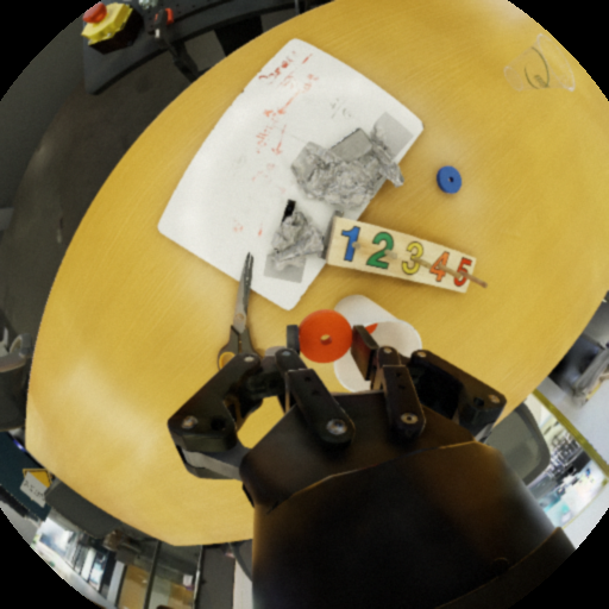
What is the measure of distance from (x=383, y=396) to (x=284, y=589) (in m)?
0.080

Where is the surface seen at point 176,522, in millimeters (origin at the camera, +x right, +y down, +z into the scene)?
(-478, 816, 604)

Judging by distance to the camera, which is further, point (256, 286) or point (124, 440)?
point (124, 440)

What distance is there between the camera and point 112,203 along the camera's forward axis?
25.1cm

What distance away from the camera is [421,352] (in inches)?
4.93

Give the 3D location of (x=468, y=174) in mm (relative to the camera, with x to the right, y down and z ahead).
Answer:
(225, -180, 264)

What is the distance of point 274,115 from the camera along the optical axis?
226 mm

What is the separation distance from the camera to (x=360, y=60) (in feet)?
0.673

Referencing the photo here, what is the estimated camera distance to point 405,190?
273 mm

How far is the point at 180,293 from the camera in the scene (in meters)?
0.303

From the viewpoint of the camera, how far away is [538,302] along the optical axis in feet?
1.139

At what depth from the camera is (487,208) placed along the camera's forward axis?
0.926 feet

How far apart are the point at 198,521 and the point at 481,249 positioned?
107.6 cm

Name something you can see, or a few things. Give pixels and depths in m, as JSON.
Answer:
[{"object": "large grey crumpled tape", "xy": [336, 189], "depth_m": 0.256}, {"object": "orange disc", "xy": [309, 336], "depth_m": 0.163}, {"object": "blue disc", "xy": [449, 181], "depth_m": 0.259}, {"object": "wooden number peg board", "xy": [431, 258], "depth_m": 0.286}, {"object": "small grey crumpled tape", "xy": [296, 249], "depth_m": 0.271}, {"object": "white board", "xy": [249, 192], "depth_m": 0.258}]

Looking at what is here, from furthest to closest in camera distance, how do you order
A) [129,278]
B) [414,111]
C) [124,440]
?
[124,440] → [129,278] → [414,111]

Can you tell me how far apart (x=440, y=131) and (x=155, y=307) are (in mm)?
455

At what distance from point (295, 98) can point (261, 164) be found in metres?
0.092

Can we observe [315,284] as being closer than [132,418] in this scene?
Yes
